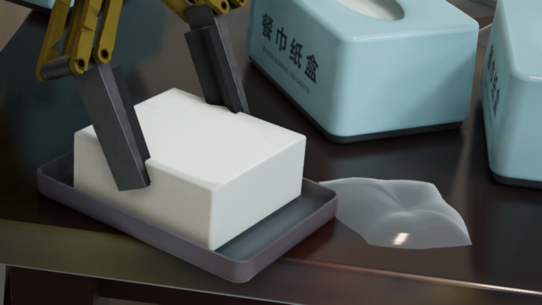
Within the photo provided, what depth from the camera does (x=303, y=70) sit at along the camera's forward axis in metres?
0.813

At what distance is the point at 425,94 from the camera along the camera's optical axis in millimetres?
799

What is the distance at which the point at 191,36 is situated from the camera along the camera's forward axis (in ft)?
2.346

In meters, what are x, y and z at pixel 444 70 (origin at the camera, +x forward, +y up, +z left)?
(0.798, 0.056, -0.118)

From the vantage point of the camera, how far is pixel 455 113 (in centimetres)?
81.7

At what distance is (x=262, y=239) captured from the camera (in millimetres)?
674

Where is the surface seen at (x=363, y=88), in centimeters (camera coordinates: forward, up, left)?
(77.6, 4.2, -6.1)

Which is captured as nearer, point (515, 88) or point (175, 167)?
point (175, 167)

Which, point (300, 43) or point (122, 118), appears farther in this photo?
point (300, 43)

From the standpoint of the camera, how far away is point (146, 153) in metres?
0.652

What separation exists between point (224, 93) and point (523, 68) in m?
0.188

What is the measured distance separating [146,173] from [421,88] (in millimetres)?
232

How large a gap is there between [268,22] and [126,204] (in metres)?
0.240

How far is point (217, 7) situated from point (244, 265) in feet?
0.545

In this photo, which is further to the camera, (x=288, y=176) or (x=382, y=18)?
(x=382, y=18)

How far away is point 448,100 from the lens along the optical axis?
81.0cm

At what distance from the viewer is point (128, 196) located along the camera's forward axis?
0.666 m
